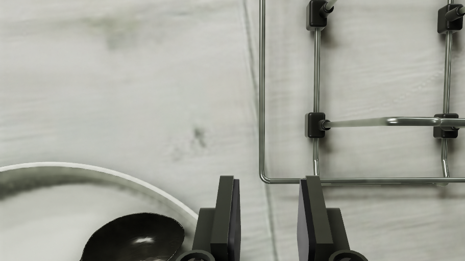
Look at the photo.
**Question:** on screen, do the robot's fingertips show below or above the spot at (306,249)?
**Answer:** Above.

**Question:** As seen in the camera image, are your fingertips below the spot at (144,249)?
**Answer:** No.

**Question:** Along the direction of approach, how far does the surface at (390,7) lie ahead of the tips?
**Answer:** 15.7 cm.

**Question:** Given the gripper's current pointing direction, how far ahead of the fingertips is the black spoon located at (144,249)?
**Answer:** 6.9 cm.

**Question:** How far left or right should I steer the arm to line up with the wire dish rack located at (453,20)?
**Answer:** Right: 11.4 cm.

